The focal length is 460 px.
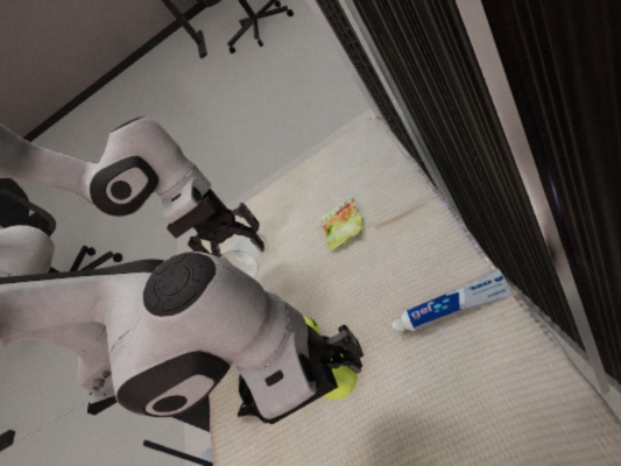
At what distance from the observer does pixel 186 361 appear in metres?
0.439

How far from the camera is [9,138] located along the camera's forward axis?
0.762 metres

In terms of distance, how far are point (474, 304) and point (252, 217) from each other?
0.445 meters

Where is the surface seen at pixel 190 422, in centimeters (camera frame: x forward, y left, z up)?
(123.7, 31.6, -50.1)

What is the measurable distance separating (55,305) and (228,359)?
186 mm

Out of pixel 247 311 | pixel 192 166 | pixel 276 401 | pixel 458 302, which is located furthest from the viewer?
pixel 192 166

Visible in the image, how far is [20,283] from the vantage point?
470 millimetres

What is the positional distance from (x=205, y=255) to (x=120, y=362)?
133mm

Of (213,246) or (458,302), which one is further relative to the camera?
(213,246)

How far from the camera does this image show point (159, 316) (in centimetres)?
41.5

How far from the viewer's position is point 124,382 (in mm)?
444

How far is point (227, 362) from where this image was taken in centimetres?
47.3

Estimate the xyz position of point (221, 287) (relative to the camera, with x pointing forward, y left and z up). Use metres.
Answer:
(0.426, 0.080, -0.049)

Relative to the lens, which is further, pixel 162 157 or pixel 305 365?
pixel 162 157

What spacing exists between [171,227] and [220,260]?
0.418m

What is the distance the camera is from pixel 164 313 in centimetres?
41.2

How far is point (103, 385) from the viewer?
3.435ft
